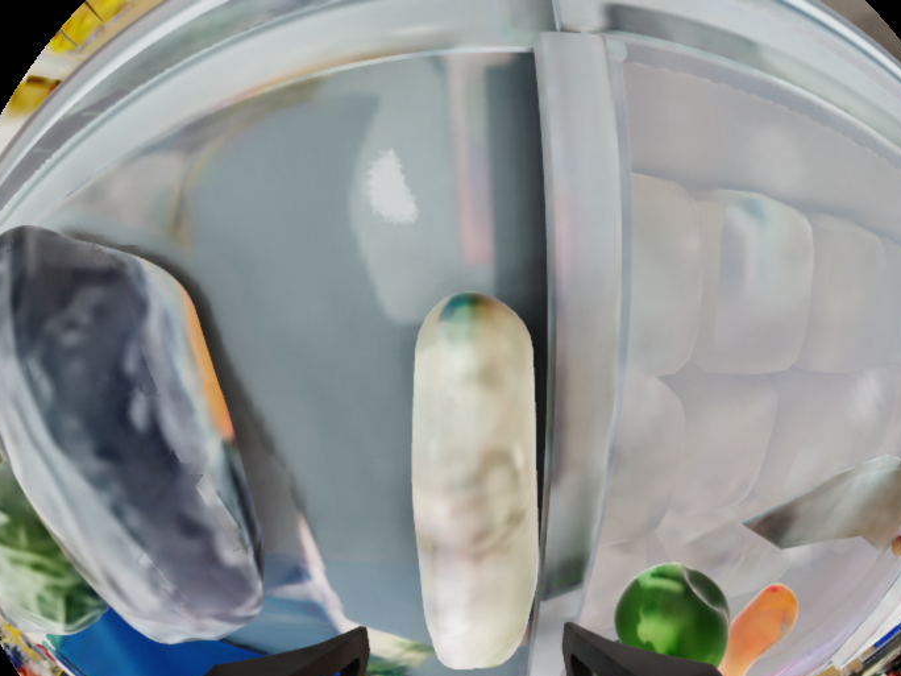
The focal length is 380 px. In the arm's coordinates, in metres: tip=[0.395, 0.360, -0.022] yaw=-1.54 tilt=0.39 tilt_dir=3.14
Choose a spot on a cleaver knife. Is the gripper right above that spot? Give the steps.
Cleaver knife: pixel (867, 513)
Spot straight below the gripper: (466, 588)
Offset right in the image ≈ 0.370 m
Offset up in the image ≈ -0.046 m, after correcting for the viewing angle (in raw pixels, the point is above the landing spot)
Image right, in the arm's axes = (cos(yaw), sin(yaw)) = (cos(-1.54), sin(-1.54)) = (0.031, -1.000)
Image up, in the arm's axes = (-sin(yaw), cos(yaw)) = (1.000, 0.031)
Move = offset right * image right + offset up * image up = 0.370 * (0.031, -1.000) + (-0.046) * (1.000, 0.031) = (-0.035, -0.371) m
New position = tip + move = (0.395, 0.360) + (-0.035, -0.371) = (0.360, -0.011) m
Distance to move = sqrt((-0.035)^2 + (-0.371)^2) = 0.373 m
Lined up (within 0.02 m)? 0.373 >= 0.02, so no
